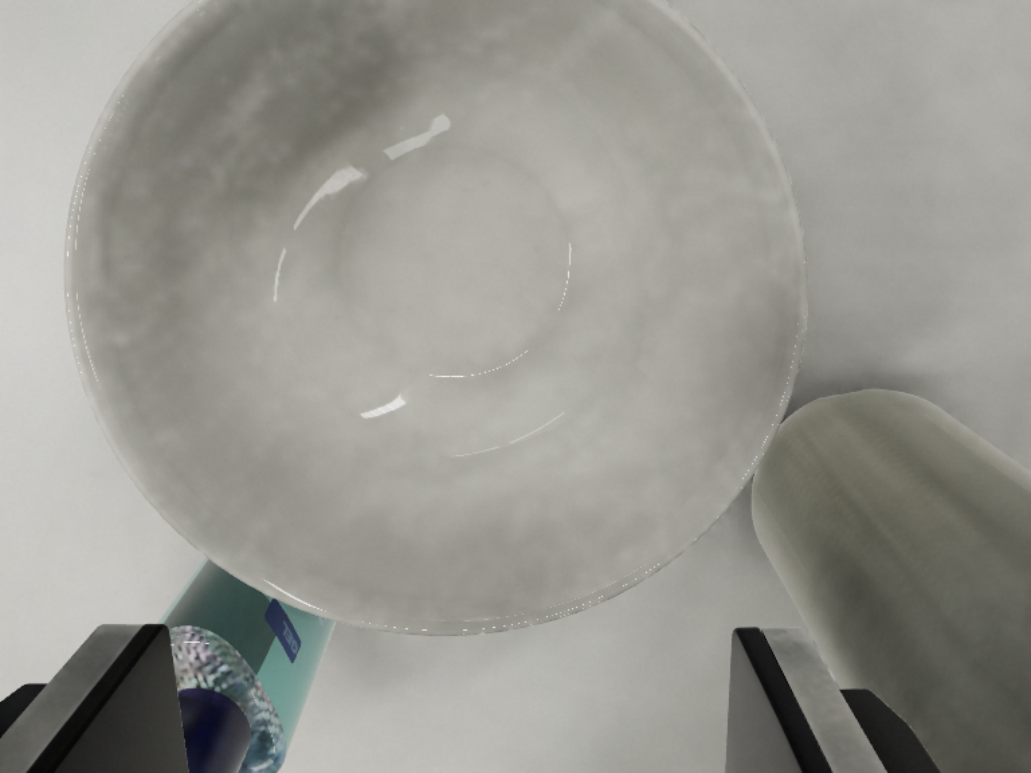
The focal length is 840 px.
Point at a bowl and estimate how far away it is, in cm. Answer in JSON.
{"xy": [540, 330], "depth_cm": 25.1}
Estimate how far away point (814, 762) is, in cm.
6.8
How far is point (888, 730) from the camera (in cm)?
7.6
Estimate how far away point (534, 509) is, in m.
0.23
